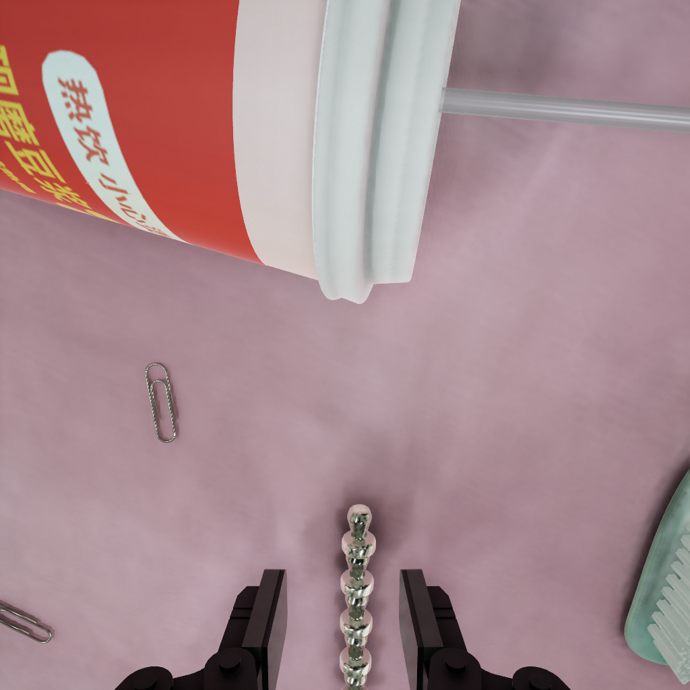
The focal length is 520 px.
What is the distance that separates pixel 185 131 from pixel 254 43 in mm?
18

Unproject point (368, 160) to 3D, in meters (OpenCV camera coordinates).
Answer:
(0.004, -0.029, 0.083)

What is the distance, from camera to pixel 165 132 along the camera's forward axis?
0.09 meters

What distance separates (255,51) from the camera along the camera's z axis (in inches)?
3.15

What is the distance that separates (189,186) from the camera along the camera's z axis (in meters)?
0.10

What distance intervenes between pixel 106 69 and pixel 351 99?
0.143 feet

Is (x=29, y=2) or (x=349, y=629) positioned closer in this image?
(x=29, y=2)

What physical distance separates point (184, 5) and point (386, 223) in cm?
4.6

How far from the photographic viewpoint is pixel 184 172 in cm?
9.4

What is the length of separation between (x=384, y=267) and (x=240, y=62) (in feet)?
0.14

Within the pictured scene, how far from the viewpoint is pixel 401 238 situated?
95 mm

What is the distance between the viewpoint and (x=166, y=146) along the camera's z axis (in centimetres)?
9.1

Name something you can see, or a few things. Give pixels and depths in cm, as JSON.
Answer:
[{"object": "beaded rod", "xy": [360, 589], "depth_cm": 17.8}, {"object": "silver paper clip", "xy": [31, 621], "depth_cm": 19.5}]

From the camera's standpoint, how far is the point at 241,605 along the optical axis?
155 millimetres

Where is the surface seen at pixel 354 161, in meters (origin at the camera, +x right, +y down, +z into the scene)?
(0.001, -0.028, 0.080)

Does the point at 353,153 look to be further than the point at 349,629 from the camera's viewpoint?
No

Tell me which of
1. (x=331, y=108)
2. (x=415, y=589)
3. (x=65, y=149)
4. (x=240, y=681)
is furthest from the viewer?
(x=415, y=589)

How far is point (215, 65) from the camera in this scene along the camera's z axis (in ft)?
0.27
